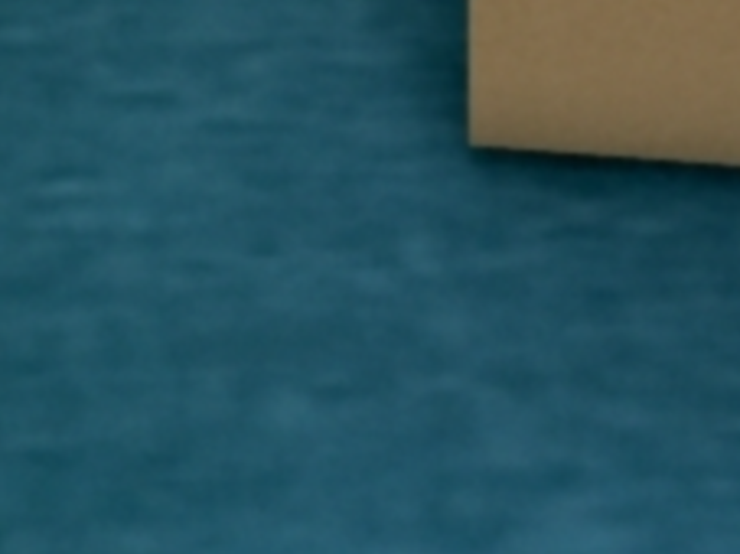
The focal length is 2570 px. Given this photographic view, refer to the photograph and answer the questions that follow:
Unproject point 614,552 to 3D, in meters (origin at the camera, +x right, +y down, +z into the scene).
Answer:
(0.016, 0.018, 0.164)

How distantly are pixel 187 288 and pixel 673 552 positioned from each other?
4.6 centimetres

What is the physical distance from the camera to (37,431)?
17.6cm

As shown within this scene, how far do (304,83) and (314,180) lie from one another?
0.052ft

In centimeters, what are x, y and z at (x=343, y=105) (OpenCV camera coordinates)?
(-0.2, -1.4, 21.2)

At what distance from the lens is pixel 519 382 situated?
0.18 meters

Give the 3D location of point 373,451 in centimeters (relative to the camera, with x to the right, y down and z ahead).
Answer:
(0.0, 1.2, 17.3)

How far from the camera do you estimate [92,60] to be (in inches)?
8.65

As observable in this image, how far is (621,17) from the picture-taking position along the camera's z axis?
7.65 inches

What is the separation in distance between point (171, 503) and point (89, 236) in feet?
0.11

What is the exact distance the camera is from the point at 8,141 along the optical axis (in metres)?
0.21

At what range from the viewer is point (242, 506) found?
0.17 m

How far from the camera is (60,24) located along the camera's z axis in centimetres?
22.5

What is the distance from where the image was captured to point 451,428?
17.5cm

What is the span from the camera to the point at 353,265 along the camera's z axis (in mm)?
192

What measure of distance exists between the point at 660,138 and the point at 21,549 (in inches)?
2.46
